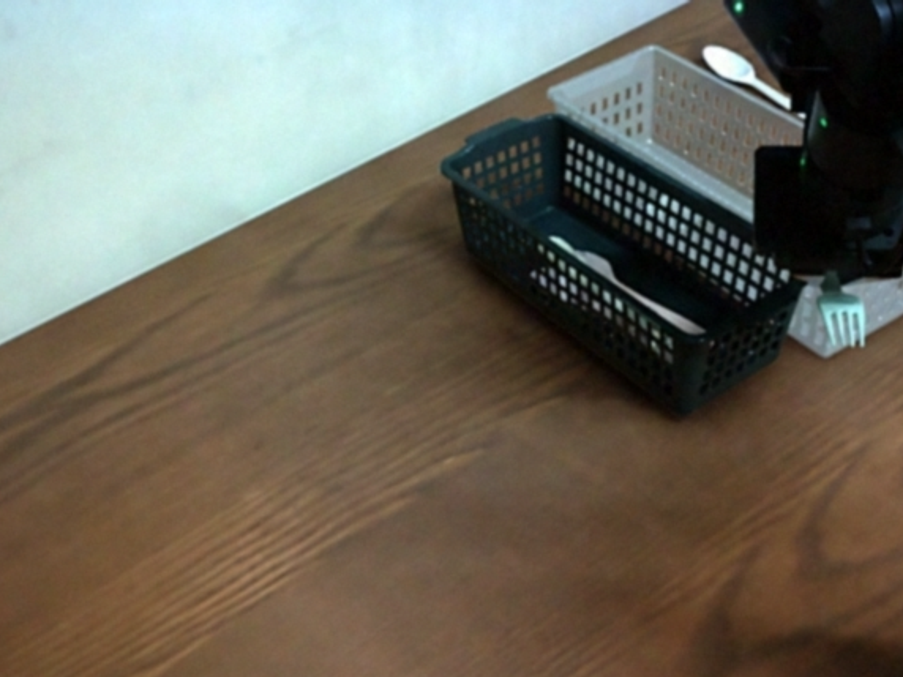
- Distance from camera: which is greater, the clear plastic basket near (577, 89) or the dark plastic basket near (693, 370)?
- the clear plastic basket
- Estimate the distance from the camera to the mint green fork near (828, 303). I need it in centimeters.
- 69.8 centimetres
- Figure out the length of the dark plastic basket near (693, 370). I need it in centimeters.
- 29.8 centimetres
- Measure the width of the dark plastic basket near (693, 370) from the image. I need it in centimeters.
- 14.1 centimetres
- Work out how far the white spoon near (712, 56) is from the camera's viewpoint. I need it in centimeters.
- 119.8 centimetres
